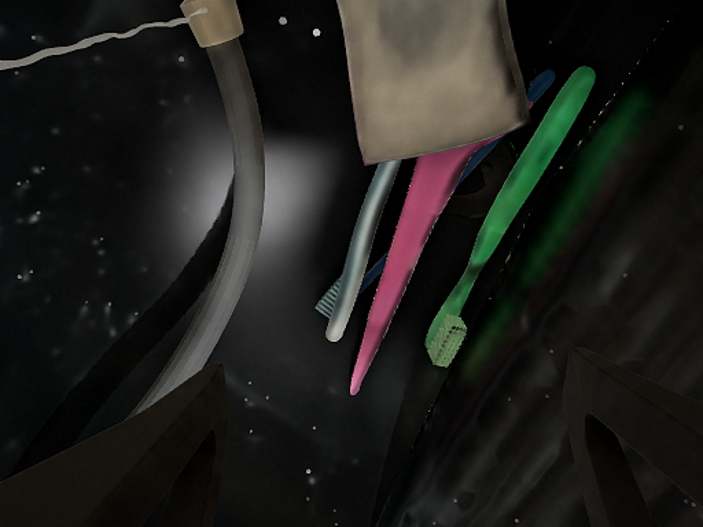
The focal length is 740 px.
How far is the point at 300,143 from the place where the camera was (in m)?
0.410

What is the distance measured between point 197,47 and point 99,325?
16.1 cm

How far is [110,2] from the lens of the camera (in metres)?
0.350

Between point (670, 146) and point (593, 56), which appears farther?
point (593, 56)

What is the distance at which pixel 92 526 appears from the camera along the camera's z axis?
8.5cm

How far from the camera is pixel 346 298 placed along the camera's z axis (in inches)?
16.20

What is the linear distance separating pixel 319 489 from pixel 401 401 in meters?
0.071

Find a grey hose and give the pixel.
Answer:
(221, 45)

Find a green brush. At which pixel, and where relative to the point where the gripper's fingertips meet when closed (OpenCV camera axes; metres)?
[514, 188], offset (0.074, -0.063, 0.222)

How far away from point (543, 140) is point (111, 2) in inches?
8.57

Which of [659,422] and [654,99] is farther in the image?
[654,99]

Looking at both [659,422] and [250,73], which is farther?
[250,73]

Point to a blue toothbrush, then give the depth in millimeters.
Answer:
(538, 83), 361 millimeters

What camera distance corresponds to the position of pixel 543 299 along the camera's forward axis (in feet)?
1.062

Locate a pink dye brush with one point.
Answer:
[446, 169]

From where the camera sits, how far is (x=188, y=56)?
14.84 inches

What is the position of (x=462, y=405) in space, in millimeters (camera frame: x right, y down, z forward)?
(55, 71, 368)

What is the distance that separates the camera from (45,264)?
389 mm

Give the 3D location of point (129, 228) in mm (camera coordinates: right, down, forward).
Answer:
(-122, -19, 409)

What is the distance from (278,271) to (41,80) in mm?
161

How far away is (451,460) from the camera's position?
0.366m
